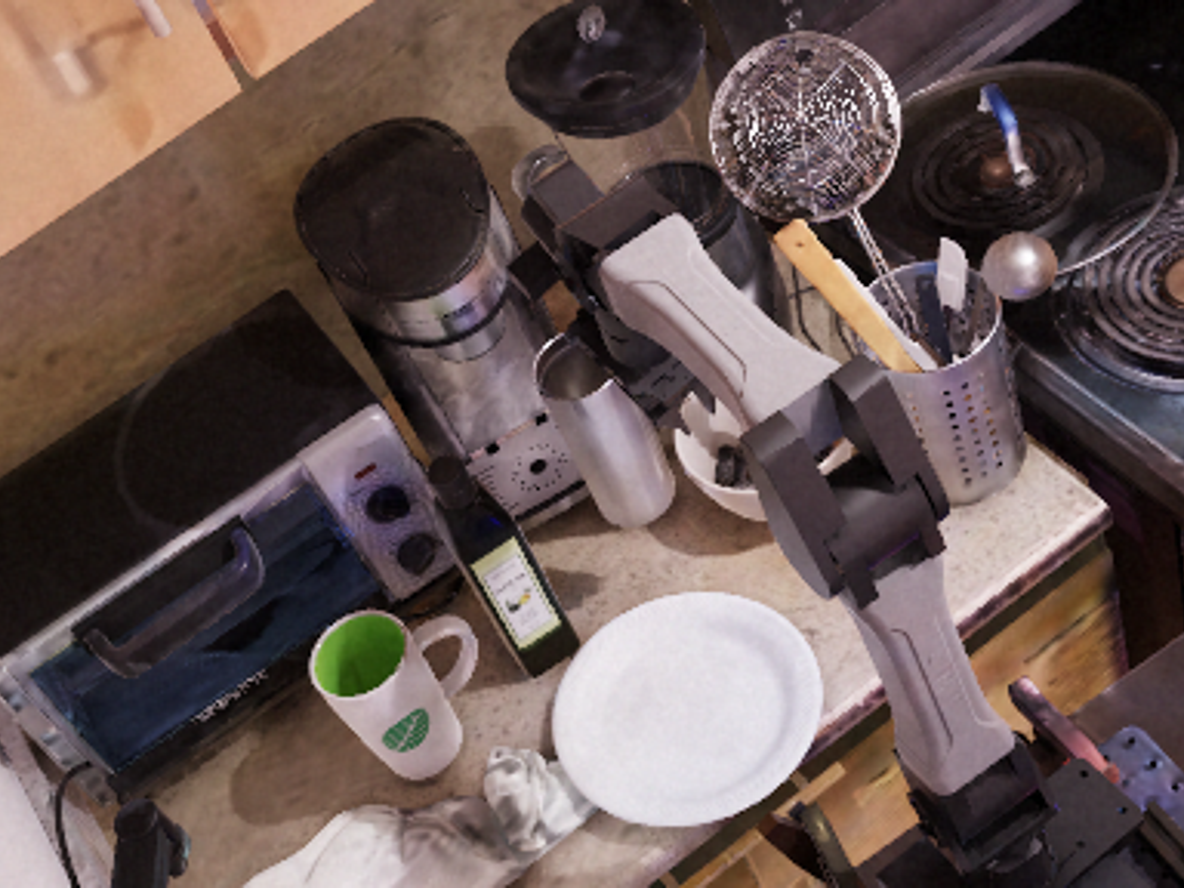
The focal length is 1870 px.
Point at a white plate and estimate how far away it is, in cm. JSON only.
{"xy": [686, 750], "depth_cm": 149.9}
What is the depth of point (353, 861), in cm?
148.1
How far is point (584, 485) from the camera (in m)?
1.690
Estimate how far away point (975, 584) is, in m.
1.523
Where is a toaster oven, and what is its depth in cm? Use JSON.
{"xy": [303, 476], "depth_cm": 154.9}
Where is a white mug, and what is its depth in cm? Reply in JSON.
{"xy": [359, 649], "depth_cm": 153.0}
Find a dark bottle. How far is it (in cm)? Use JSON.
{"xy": [501, 571], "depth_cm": 149.1}
